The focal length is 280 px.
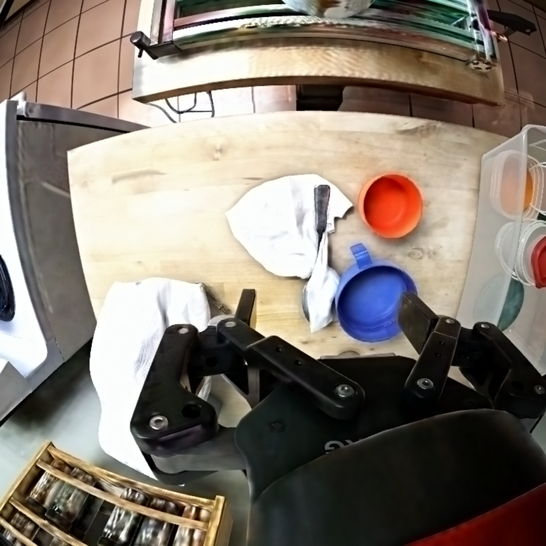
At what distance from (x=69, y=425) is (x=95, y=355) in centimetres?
35.8

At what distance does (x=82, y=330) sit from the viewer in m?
0.621

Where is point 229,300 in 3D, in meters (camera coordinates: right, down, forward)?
(-0.063, 0.039, 0.400)

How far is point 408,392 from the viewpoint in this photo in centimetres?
7.0

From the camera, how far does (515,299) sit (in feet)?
1.139

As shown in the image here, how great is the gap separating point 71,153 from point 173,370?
0.450 metres

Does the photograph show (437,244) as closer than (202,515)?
No

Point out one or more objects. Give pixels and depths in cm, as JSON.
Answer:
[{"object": "blue bowl", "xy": [379, 305], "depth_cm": 37.7}, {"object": "spice rack jar", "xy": [65, 507], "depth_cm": 21.3}, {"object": "metal spoon", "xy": [321, 223], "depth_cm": 34.4}, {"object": "plastic tub", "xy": [530, 212], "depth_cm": 27.0}, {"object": "white napkin", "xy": [286, 208], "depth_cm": 33.8}, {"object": "clear plastic container", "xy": [488, 228], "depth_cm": 28.8}]

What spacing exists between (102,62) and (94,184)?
1367 millimetres

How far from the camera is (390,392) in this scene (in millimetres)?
77

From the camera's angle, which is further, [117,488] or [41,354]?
[41,354]

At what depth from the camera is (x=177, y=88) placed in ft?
1.146

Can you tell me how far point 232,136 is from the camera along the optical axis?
325mm

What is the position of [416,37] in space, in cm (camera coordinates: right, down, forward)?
(19.7, -32.4, 25.4)

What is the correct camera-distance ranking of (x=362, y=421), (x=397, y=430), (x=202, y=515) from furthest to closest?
(x=202, y=515)
(x=362, y=421)
(x=397, y=430)

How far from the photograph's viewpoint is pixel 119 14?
0.915 m

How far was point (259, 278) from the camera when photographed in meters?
0.385

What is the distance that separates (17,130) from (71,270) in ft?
1.225
